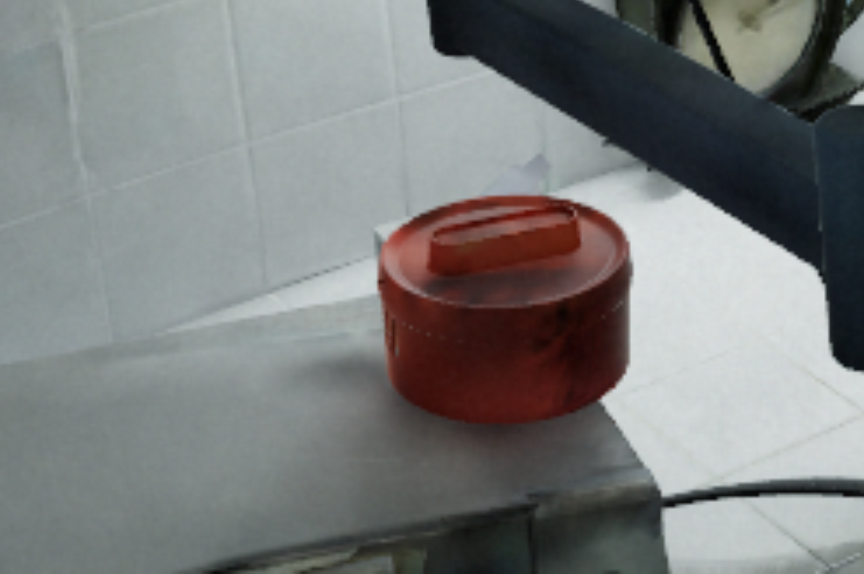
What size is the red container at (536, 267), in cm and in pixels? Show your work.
True span ≈ 11.7 cm
Opposite edges: (382, 309), (628, 309)
Span in the image = 628 - 382 = 246 px
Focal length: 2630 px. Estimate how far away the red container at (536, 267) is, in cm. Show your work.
Distance from the camera = focal length × true span / span in the image = 2630 × 11.7 / 246 = 125.1 cm
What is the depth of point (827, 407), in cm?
160.2
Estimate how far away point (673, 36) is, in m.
1.832
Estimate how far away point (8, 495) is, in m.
1.204
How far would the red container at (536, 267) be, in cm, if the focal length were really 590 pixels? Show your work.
Distance from the camera = focal length × true span / span in the image = 590 × 11.7 / 246 = 28.1 cm
